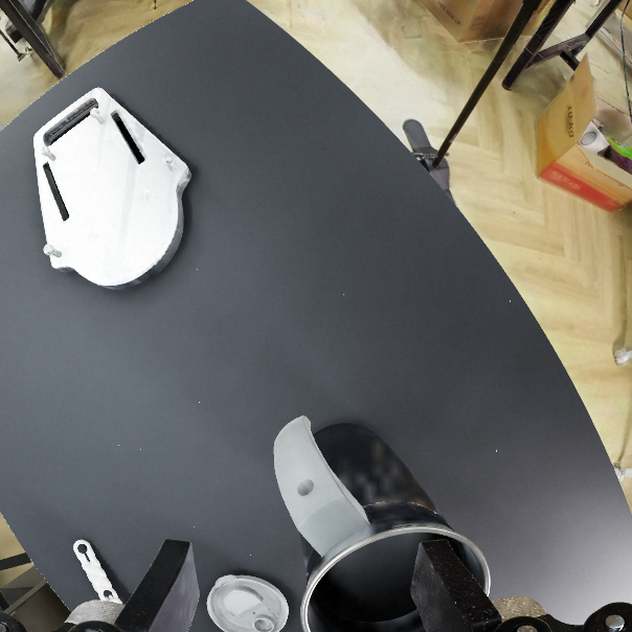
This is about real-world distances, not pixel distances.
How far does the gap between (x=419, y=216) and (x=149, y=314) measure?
0.30 m

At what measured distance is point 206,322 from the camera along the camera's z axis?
36.3 cm

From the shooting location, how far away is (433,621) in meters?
0.07

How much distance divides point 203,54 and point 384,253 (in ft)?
1.19

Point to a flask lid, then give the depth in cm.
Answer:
(249, 606), 31.1 cm

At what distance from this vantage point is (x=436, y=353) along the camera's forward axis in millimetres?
368

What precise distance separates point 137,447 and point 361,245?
0.32 m

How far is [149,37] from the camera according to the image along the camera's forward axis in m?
0.41

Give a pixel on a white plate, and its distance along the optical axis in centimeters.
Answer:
(88,164), 35.5 centimeters

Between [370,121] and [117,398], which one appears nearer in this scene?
[117,398]

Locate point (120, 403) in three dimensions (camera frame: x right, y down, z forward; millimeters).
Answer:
(-203, 93, 349)

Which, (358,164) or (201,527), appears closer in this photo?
(201,527)

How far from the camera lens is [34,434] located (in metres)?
0.34

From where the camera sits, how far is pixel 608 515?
35.0 centimetres

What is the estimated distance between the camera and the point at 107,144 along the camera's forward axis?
1.178 ft

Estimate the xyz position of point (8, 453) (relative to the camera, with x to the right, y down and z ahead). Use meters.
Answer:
(-0.377, 0.175, 0.332)

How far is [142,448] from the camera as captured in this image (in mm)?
344

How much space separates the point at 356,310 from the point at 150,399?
228 millimetres
